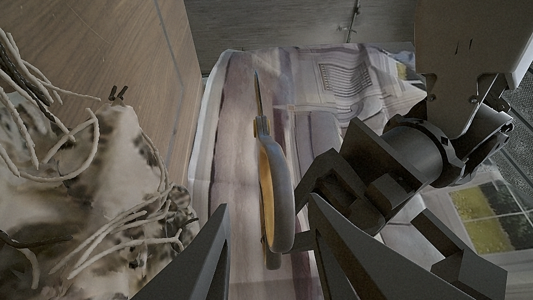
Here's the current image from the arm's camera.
Point (134, 294), the scissors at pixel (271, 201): which is nearer to the fingertips? scissors
the 3d offset from hand to point (388, 216) in hand frame
(Unit: cm) Leave out the unit. Positive means right and up and forward. [+10, -7, +6]
Could you estimate how far point (10, 272) is from the camera in cm? Leave out the unit. 16
